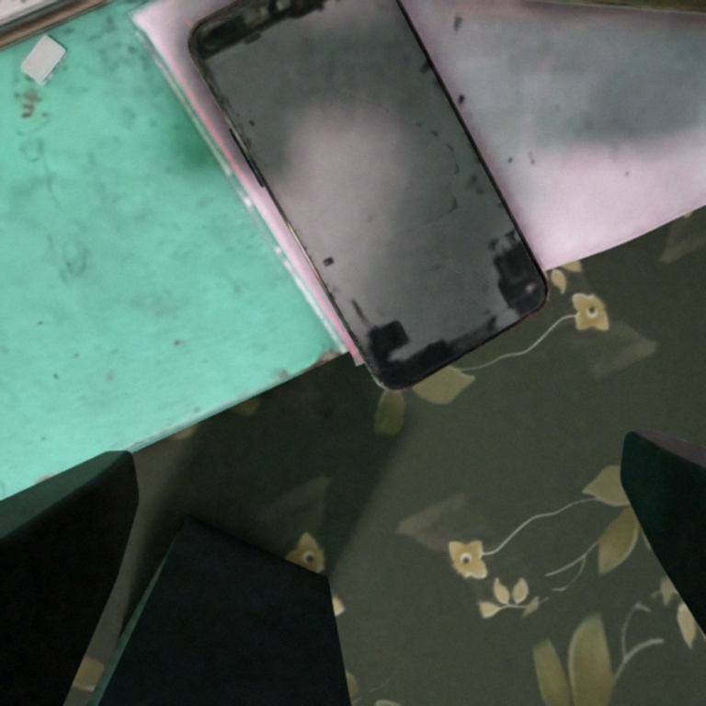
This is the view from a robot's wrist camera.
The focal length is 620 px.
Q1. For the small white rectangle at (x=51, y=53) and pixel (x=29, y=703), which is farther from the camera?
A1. The small white rectangle at (x=51, y=53)

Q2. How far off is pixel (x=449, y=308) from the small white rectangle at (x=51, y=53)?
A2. 172 mm

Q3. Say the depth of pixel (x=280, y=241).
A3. 237 mm

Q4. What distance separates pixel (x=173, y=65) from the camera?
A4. 228 mm

